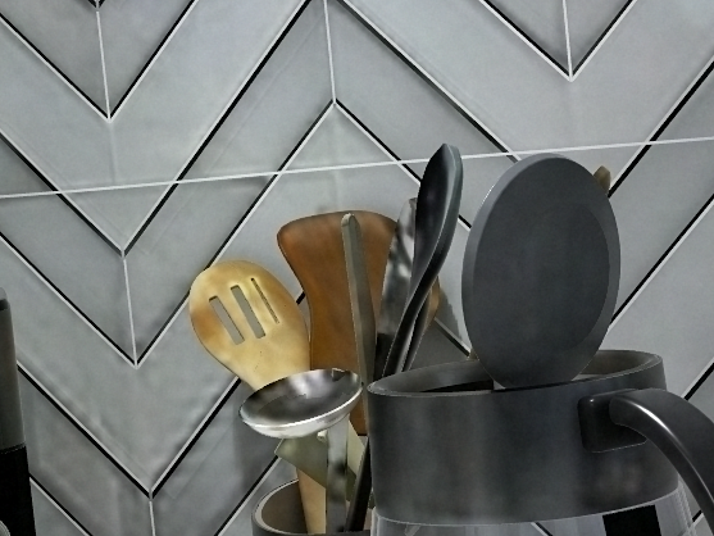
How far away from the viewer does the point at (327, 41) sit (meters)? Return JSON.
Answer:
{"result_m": 1.68}
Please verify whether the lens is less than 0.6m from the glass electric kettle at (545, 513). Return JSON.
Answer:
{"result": false}
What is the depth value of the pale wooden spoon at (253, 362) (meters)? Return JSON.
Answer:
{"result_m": 1.63}
